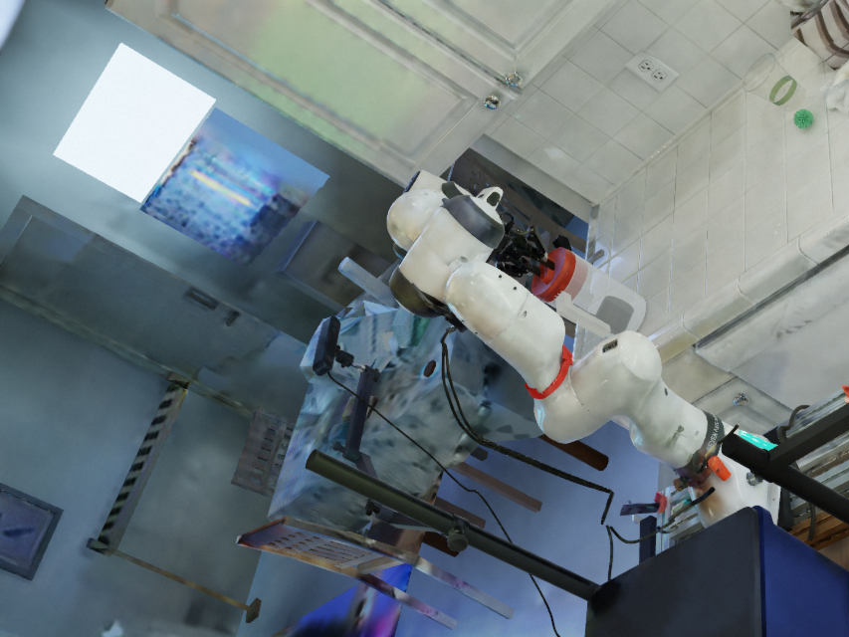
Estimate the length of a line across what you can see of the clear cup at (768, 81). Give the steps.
Real size ≈ 13.1 cm
Endpoints: (751, 64), (796, 109)
Size in pixels = √((796 − 751)² + (109 − 64)²) = 64 px
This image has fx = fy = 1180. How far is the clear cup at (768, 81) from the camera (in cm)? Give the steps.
Depth = focal length × real size / size in pixels = 1180 × 13.1 / 64 = 241.5 cm
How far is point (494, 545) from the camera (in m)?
1.90
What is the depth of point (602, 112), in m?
2.81
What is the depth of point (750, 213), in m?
2.40
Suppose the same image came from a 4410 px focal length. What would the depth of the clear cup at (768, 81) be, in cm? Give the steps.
Depth = focal length × real size / size in pixels = 4410 × 13.1 / 64 = 902.7 cm
